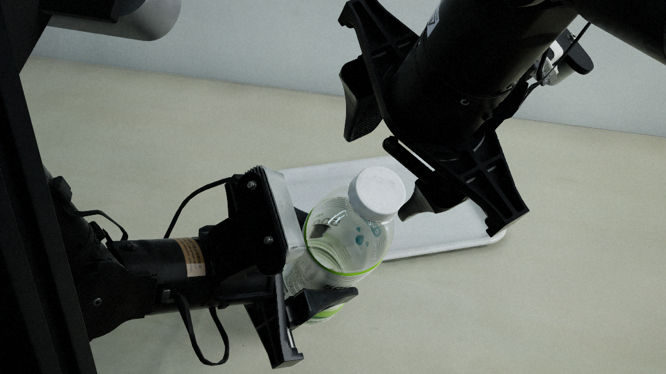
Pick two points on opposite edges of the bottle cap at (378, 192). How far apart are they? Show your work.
True size ≈ 4.1 cm
Endpoints: (358, 213), (397, 174)
Apparent size = sqrt((397 - 358)^2 + (213 - 174)^2) = 55 px
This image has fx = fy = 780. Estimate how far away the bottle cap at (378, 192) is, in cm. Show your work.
Depth = focal length * true size / apparent size = 780 * 4.1 / 55 = 58.1 cm
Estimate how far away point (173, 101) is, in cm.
115.9
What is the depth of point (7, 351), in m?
0.307
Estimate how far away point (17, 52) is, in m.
0.259
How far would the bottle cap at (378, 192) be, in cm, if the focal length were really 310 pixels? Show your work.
Depth = focal length * true size / apparent size = 310 * 4.1 / 55 = 23.1 cm
